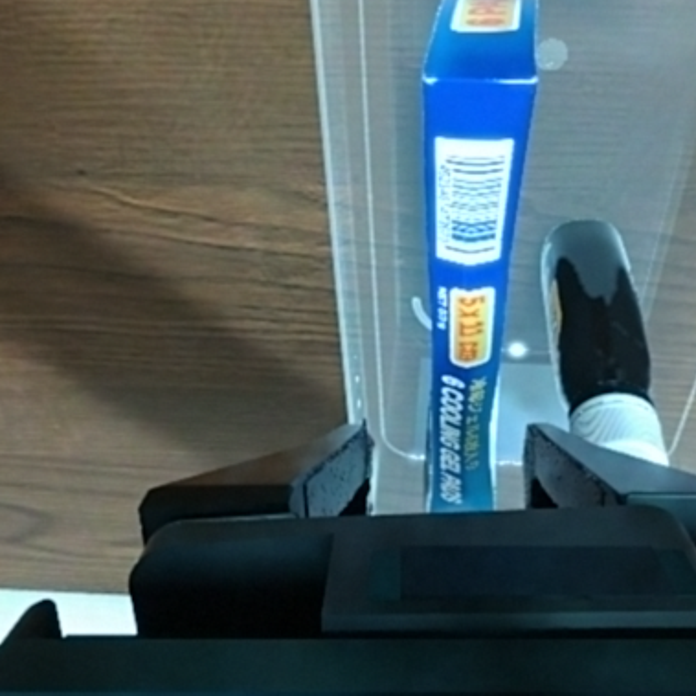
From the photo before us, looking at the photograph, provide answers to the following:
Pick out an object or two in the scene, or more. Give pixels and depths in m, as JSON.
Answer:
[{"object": "dark bottle", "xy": [588, 331], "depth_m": 0.239}, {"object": "blue box", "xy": [465, 221], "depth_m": 0.173}]

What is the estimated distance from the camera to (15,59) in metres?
0.277

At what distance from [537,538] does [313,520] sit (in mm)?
28

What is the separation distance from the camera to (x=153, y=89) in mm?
277

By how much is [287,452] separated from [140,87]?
7.91 inches

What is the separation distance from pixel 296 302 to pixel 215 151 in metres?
0.083

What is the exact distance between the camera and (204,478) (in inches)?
4.32

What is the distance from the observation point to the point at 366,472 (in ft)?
0.523

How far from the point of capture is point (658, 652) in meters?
0.072

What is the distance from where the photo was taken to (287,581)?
0.309 feet

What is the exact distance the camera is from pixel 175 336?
0.371 m

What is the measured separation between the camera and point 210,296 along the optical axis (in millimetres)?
348

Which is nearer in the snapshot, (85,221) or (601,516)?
(601,516)

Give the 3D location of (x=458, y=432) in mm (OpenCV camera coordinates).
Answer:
(35, 26, 224)

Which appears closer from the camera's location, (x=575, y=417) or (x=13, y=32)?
(x=575, y=417)

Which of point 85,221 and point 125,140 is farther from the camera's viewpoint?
point 85,221

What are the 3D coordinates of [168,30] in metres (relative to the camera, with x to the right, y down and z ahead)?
(-0.066, -0.117, 0.259)
